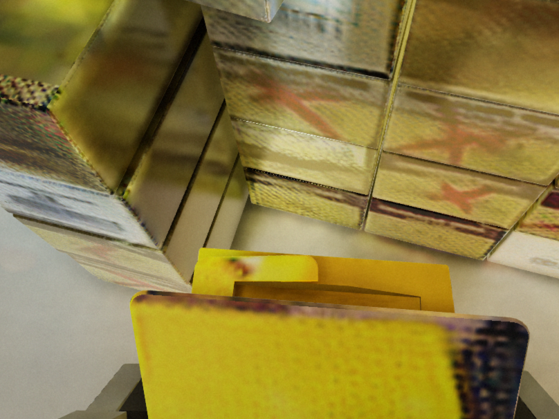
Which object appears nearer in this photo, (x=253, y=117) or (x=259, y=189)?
(x=253, y=117)

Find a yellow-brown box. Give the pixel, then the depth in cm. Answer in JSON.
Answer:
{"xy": [200, 186], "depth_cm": 14.5}

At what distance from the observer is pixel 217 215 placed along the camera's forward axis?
0.546 ft

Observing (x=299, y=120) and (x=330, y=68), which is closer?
(x=330, y=68)

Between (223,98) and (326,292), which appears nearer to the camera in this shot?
(326,292)

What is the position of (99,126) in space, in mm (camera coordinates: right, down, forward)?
(-35, -16, 93)

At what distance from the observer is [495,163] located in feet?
0.42

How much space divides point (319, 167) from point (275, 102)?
33mm

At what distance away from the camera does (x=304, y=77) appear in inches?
4.76

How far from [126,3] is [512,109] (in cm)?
8.7

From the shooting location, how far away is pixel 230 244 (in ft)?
0.63

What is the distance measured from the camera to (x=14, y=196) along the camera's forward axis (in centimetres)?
12.2

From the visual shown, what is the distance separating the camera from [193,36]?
0.408 ft

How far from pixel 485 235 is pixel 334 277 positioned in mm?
107

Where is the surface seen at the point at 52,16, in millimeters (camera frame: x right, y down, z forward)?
(-42, -35, 88)

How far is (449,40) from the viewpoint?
9.7 centimetres

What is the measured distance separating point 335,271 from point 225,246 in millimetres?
110

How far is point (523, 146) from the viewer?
119mm
